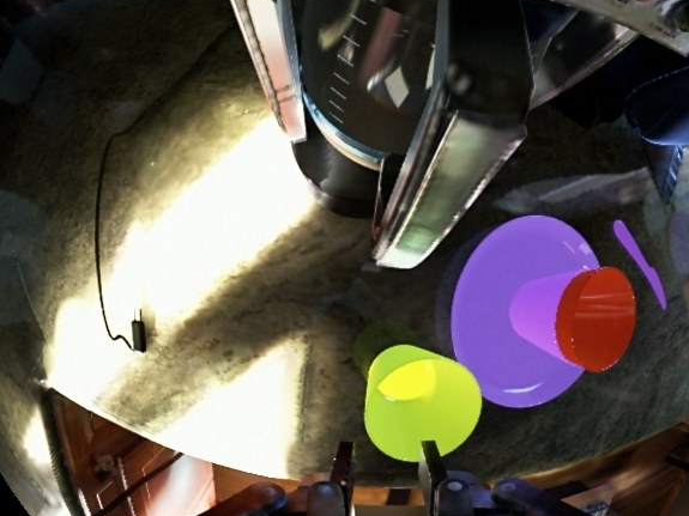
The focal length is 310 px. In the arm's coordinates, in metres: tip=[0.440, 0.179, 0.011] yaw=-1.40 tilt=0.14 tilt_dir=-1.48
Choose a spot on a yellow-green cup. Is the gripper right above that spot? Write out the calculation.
Yellow-green cup: at (412, 393)
Where the gripper would land: (369, 392)
Gap right in the picture ≈ 0.042 m
Gap up in the picture ≈ -0.016 m
Picture right, in the arm's axes = (cos(yaw), sin(yaw)) = (cos(-1.40), sin(-1.40)) = (0.170, -0.985)
Picture up, in the arm's axes = (-sin(yaw), cos(yaw)) = (0.985, 0.170)
Move = gap right × picture right + gap up × picture up = 0.042 × (0.170, -0.985) + (-0.016) × (0.985, 0.170) = (-0.009, -0.044) m
Target = tip + move = (0.440, 0.179) + (-0.009, -0.044) = (0.431, 0.135) m
Length of the move = √((-0.009)² + (-0.044)²) = 0.045 m
Lined up (within 0.02 m)? 0.045 ≥ 0.02, so no
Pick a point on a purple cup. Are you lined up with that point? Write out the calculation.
Purple cup: at (533, 295)
Where the gripper would land: (369, 392)
Gap right in the picture ≈ 0.132 m
Gap up in the picture ≈ 0.074 m
Picture right, in the arm's axes = (cos(yaw), sin(yaw)) = (cos(-1.40), sin(-1.40)) = (0.170, -0.985)
Picture up, in the arm's axes = (-sin(yaw), cos(yaw)) = (0.985, 0.170)
Move = gap right × picture right + gap up × picture up = 0.132 × (0.170, -0.985) + 0.074 × (0.985, 0.170) = (0.095, -0.117) m
Target = tip + move = (0.440, 0.179) + (0.095, -0.117) = (0.535, 0.062) m
Length of the move = √(0.095² + (-0.117)²) = 0.151 m
Lined up (within 0.02 m)? 0.151 ≥ 0.02, so no
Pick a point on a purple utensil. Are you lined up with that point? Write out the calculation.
Purple utensil: at (630, 243)
Where the gripper would land: (369, 392)
Gap right in the picture ≈ 0.329 m
Gap up in the picture ≈ 0.123 m
Picture right, in the arm's axes = (cos(yaw), sin(yaw)) = (cos(-1.40), sin(-1.40)) = (0.170, -0.985)
Picture up, in the arm's axes = (-sin(yaw), cos(yaw)) = (0.985, 0.170)
Move = gap right × picture right + gap up × picture up = 0.329 × (0.170, -0.985) + 0.123 × (0.985, 0.170) = (0.177, -0.303) m
Target = tip + move = (0.440, 0.179) + (0.177, -0.303) = (0.617, -0.124) m
Length of the move = √(0.177² + (-0.303)²) = 0.351 m
Lined up (within 0.02 m)? 0.351 ≥ 0.02, so no
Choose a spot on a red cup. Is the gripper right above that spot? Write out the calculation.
Red cup: at (584, 331)
Where the gripper would land: (369, 392)
Gap right in the picture ≈ 0.187 m
Gap up in the picture ≈ 0.038 m
Picture right, in the arm's axes = (cos(yaw), sin(yaw)) = (cos(-1.40), sin(-1.40)) = (0.170, -0.985)
Picture up, in the arm's axes = (-sin(yaw), cos(yaw)) = (0.985, 0.170)
Move = gap right × picture right + gap up × picture up = 0.187 × (0.170, -0.985) + 0.038 × (0.985, 0.170) = (0.069, -0.178) m
Target = tip + move = (0.440, 0.179) + (0.069, -0.178) = (0.509, 0.001) m
Length of the move = √(0.069² + (-0.178)²) = 0.191 m
Lined up (within 0.02 m)? 0.191 ≥ 0.02, so no
